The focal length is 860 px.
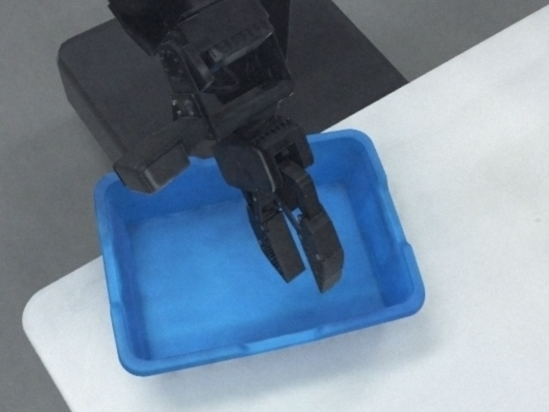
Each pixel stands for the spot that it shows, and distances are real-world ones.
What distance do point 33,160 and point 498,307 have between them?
128.8cm

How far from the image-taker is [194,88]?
2.345 ft

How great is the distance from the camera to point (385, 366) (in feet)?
3.054

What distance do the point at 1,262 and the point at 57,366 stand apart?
0.966 m

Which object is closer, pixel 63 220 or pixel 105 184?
pixel 105 184

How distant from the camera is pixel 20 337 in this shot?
5.716 feet

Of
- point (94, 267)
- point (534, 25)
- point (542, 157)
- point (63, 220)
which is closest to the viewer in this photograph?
point (94, 267)

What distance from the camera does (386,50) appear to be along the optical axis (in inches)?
84.55

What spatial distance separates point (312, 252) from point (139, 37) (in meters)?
0.250

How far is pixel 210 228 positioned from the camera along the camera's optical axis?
3.314 feet

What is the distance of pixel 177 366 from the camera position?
84.5 centimetres

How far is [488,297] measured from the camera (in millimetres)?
975

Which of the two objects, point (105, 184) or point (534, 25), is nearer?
point (105, 184)

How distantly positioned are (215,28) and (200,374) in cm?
38.6

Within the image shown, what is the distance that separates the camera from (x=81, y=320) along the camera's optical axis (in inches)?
37.43

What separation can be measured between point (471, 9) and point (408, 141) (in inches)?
49.97

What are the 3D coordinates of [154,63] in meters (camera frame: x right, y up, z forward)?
(-0.242, 0.287, 1.748)

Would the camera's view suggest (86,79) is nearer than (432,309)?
No

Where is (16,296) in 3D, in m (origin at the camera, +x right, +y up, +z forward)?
(-0.527, -0.185, 1.787)

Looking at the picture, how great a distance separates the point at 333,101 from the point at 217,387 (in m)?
0.913

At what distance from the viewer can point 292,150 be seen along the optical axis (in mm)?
770

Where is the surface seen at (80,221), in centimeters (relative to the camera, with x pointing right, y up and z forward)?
(-41.8, -3.4, 188.0)

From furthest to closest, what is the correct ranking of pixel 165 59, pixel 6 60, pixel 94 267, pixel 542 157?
pixel 6 60, pixel 542 157, pixel 94 267, pixel 165 59
